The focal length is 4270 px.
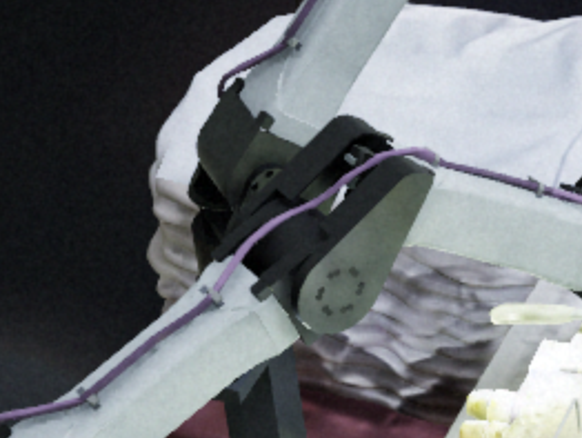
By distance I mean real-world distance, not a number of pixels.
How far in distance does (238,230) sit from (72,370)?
155.4cm

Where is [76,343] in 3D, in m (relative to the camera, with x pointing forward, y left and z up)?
(4.367, 0.219, -0.127)

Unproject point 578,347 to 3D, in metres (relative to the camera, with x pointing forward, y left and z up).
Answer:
(2.690, -0.182, -0.081)

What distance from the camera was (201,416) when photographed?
3453 millimetres

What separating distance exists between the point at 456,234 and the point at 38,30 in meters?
2.11

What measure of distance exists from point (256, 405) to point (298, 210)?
15.37 inches

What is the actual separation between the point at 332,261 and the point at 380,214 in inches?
1.72

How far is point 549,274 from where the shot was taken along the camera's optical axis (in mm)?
2877

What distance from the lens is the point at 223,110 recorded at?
3.05 m

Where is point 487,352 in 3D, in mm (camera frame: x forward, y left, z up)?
(3321, -153, -104)

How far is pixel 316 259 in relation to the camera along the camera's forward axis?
9.003ft

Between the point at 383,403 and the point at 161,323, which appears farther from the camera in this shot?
the point at 383,403

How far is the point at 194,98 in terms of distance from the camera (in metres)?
3.49

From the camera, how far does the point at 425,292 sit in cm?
332.7

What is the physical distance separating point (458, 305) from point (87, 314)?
1149 mm

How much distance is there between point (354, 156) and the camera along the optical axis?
279.2 cm

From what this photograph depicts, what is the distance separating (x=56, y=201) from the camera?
4586 mm

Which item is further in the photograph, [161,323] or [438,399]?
[438,399]

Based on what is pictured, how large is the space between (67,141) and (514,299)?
1.45 metres

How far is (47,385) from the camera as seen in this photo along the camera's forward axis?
431.4 centimetres
